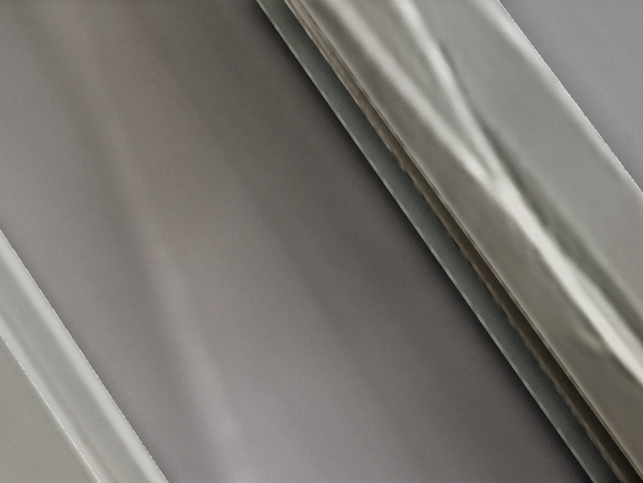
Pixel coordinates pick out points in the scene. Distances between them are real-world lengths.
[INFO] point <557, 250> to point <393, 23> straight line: 2 inches
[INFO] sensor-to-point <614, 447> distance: 14 inches
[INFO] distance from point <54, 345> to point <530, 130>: 4 inches
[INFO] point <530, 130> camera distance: 15 inches
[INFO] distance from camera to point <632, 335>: 14 inches
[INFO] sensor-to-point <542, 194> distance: 15 inches
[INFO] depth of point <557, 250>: 14 inches
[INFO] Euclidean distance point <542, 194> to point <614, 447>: 2 inches
